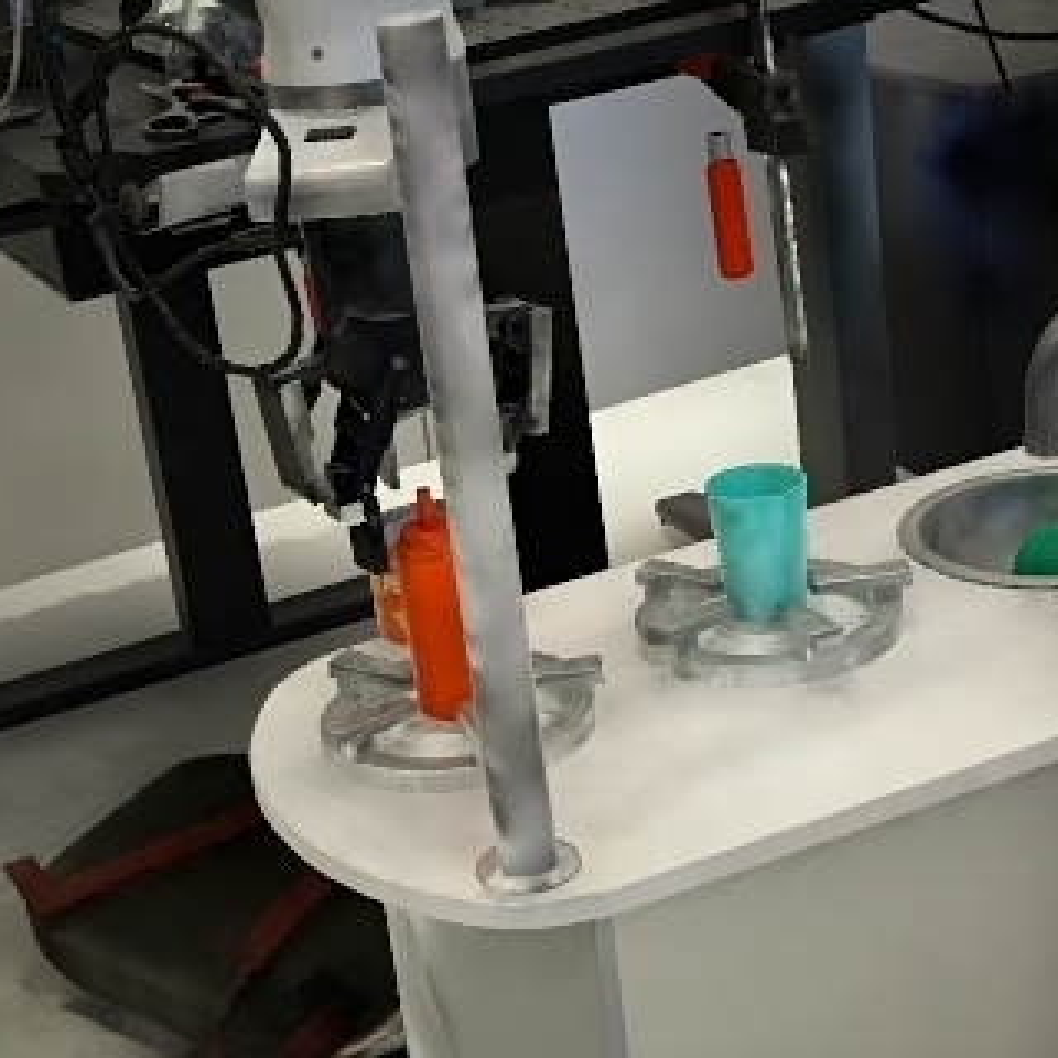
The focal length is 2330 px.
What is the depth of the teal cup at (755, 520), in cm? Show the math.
True size: about 8.1 cm
Edge pixels: (755, 462), (755, 624)
Apparent size = 624 - 462 = 162 px
Distance = focal length * true size / apparent size = 2330 * 8.1 / 162 = 116.5 cm
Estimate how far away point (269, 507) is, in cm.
274.3
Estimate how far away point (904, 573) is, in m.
1.140
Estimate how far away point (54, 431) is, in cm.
259.9
